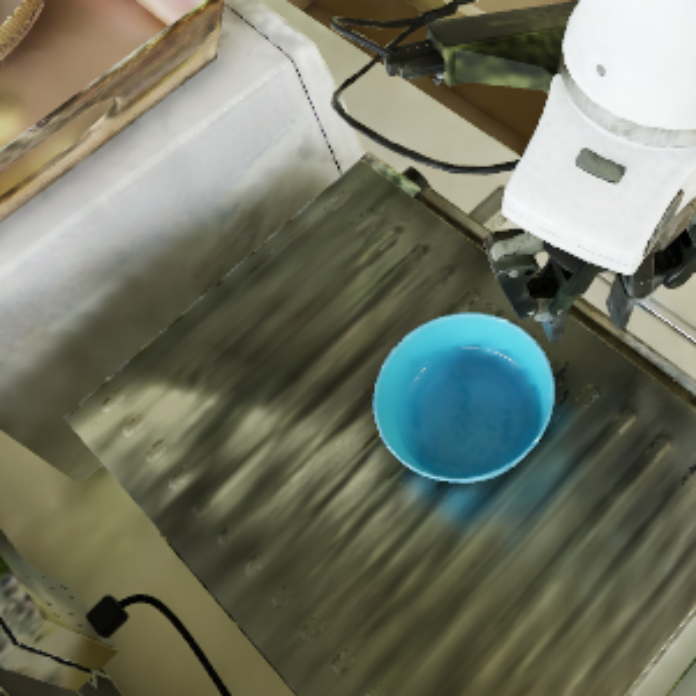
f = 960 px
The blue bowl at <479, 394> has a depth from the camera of 65.5 centimetres.
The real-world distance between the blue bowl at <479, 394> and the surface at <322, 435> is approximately 11.1 centimetres.
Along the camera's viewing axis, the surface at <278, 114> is 81.1 centimetres out.
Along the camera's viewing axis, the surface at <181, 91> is 79.1 centimetres out.
